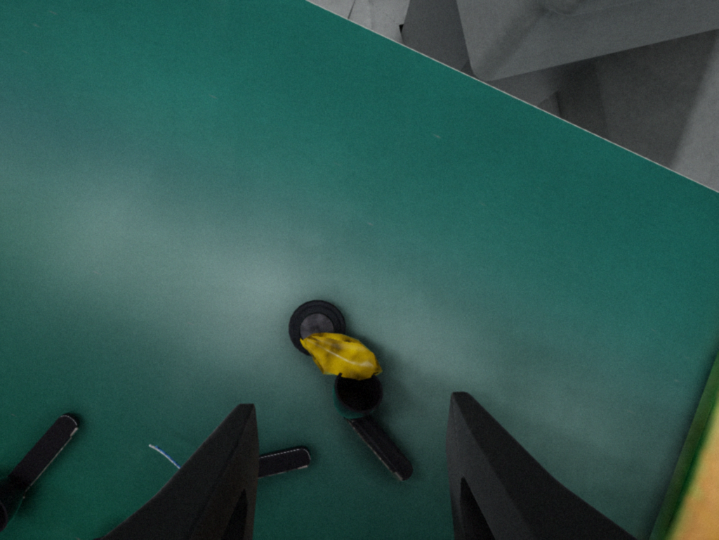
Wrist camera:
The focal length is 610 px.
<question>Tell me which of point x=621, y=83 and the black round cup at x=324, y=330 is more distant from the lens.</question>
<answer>point x=621, y=83</answer>
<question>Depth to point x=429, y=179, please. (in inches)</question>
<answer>6.8 inches</answer>
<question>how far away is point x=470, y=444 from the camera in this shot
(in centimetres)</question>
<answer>9.3 centimetres</answer>
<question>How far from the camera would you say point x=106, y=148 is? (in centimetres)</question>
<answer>17.0 centimetres</answer>
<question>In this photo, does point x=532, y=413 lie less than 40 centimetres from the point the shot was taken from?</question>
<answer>yep</answer>
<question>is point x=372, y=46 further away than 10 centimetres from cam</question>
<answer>yep</answer>
